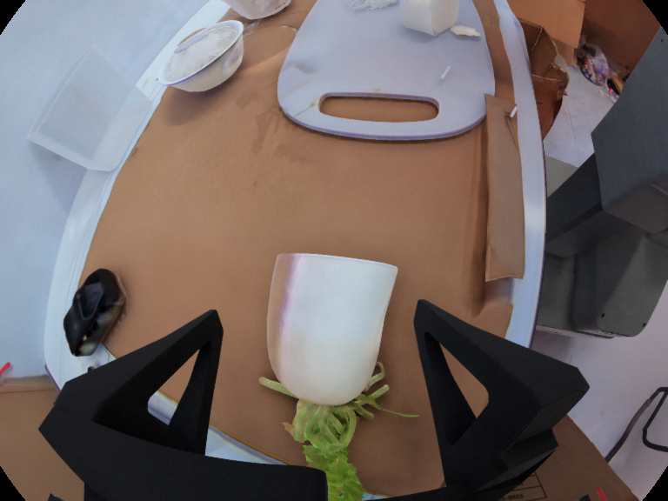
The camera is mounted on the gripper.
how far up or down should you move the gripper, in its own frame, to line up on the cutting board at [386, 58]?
Up by 140 mm.

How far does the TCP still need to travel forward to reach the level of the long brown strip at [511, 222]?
43 mm.

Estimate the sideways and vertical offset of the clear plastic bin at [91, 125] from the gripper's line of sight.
Left by 279 mm, up by 113 mm.

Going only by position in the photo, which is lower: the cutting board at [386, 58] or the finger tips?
The finger tips.

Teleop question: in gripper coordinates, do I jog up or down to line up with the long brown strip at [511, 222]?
Up.

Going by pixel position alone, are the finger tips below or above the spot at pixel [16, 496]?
Above.

